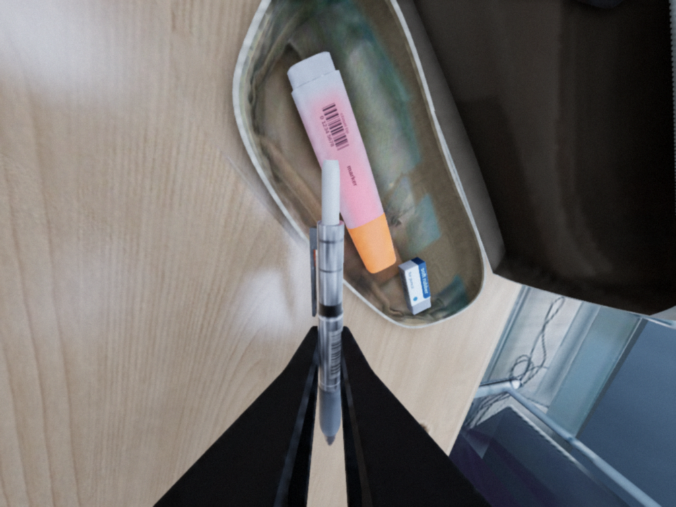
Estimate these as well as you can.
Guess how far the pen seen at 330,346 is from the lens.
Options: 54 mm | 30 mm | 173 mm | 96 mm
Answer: 96 mm
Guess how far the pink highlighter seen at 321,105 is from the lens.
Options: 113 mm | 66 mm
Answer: 113 mm
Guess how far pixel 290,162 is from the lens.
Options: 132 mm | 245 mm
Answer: 132 mm
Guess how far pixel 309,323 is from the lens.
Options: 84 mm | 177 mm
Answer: 177 mm
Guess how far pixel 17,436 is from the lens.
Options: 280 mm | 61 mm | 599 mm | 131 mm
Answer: 131 mm
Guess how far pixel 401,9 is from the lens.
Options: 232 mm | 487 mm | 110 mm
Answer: 110 mm
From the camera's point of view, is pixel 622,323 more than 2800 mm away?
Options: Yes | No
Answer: No
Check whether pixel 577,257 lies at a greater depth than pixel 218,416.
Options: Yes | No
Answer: No
